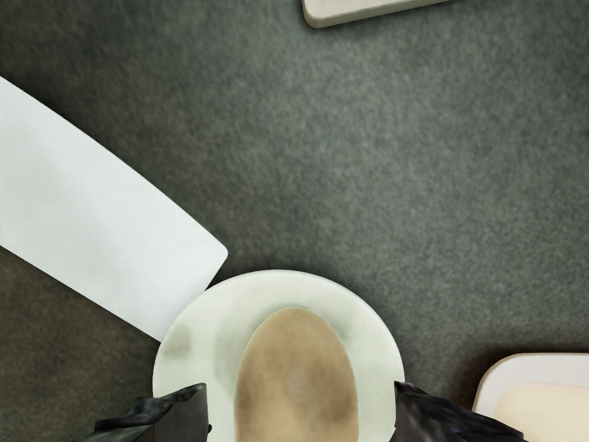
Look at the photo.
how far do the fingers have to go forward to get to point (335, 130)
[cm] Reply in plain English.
About 0.9 cm, forward only.
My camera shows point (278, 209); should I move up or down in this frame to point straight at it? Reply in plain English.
Move up in the image.
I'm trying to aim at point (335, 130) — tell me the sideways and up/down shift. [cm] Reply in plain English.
1.3 cm to the right and 9.4 cm up, roughly.
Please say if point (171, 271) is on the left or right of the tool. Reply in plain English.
Looks like left.
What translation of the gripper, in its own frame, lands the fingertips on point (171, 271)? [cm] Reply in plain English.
The fingertips will meet point (171, 271) after a gripper-frame move of 5.1 cm to the left, 4.1 cm up and 1.9 cm forward.
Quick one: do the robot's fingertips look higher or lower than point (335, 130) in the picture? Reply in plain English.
In the picture, the robot's fingertips appear lower than point (335, 130).
